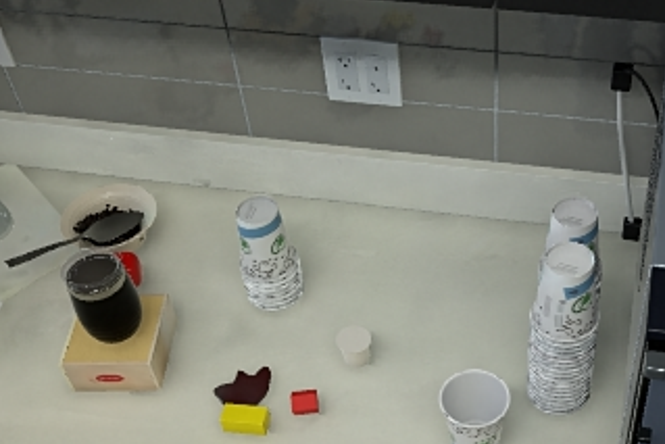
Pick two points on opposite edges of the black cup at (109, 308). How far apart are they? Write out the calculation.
Actual size ≈ 8.2 cm
Endpoints: (79, 319), (139, 299)
Apparent size = √((139 − 79)² + (319 − 299)²) = 63 px
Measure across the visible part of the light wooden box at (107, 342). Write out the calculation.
Actual size ≈ 14.7 cm
Endpoints: (64, 342), (172, 342)
Apparent size = 172 − 64 = 108 px
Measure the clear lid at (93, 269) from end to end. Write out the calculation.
Actual size ≈ 8.5 cm
Endpoints: (60, 269), (122, 269)
Apparent size = 122 − 60 = 62 px
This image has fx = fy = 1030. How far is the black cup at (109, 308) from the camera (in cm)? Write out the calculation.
Depth = focal length × actual size ÷ apparent size = 1030 × 8.2 ÷ 63 = 134.1 cm
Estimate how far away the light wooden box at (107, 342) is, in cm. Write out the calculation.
Depth = focal length × actual size ÷ apparent size = 1030 × 14.7 ÷ 108 = 140.2 cm
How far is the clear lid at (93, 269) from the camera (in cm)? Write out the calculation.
Depth = focal length × actual size ÷ apparent size = 1030 × 8.5 ÷ 62 = 141.2 cm
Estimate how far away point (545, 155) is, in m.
1.574
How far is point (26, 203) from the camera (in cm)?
172.7
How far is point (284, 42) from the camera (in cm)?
150.9
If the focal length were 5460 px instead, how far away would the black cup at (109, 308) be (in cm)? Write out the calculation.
Depth = focal length × actual size ÷ apparent size = 5460 × 8.2 ÷ 63 = 710.7 cm
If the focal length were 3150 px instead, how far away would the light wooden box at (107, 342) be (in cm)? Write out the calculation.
Depth = focal length × actual size ÷ apparent size = 3150 × 14.7 ÷ 108 = 428.8 cm
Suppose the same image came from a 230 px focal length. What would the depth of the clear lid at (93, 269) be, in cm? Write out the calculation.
Depth = focal length × actual size ÷ apparent size = 230 × 8.5 ÷ 62 = 31.5 cm
